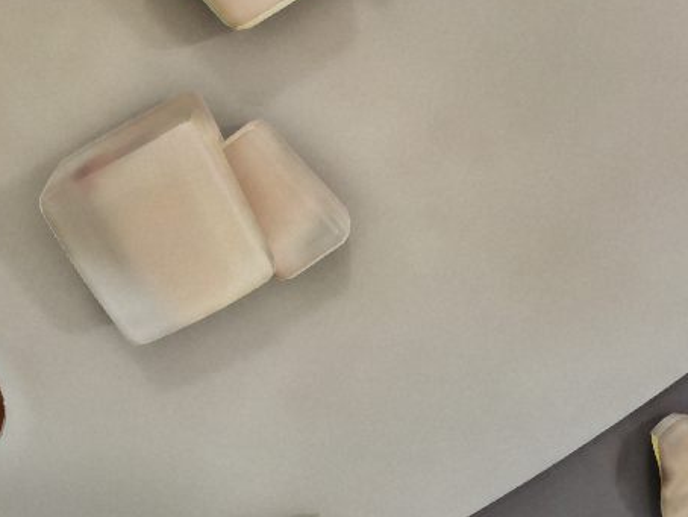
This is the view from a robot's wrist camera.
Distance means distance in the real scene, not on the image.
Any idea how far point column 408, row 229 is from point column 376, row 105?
2.2 cm.
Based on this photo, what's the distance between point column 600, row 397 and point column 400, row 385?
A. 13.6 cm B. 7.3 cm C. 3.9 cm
C
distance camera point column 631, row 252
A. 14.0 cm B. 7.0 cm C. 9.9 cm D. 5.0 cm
A
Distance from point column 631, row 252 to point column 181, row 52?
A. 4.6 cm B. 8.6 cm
B
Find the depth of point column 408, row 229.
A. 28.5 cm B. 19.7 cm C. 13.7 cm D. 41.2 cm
C
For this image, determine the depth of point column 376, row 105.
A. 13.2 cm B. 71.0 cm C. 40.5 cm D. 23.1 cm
A
